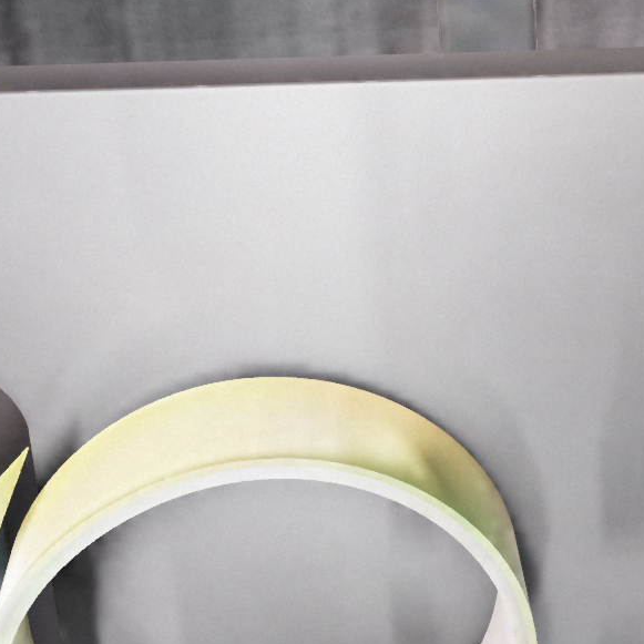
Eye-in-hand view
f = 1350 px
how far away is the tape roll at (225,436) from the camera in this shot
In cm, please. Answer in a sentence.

The camera is separated from the tape roll at (225,436) by 19.6 centimetres.

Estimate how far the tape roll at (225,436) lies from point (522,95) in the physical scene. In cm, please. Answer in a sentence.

Point (522,95) and the tape roll at (225,436) sit about 6.5 centimetres from each other.

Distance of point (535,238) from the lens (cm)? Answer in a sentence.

The scene depth at point (535,238) is 20.3 centimetres.

